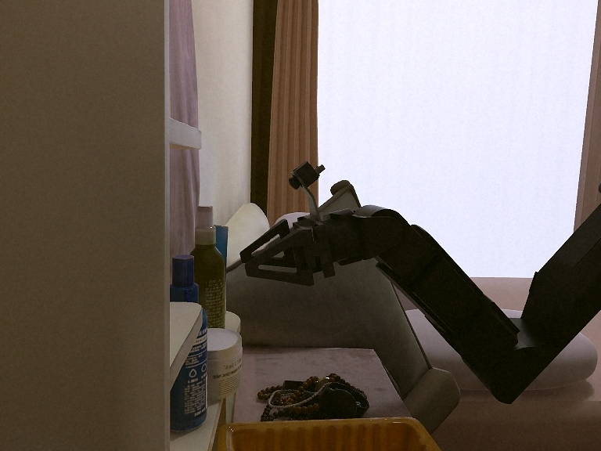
### what depth is point (441,425) at
110.8 cm

### How much distance separates the camera from point (471,395)?
116.9 cm

### what is distance of point (112,174) to the camera
20.1 cm

### Camera-to-point (543,301) range?
69.7 cm

### nearer the camera? point (577,229) or point (492,445)
point (577,229)

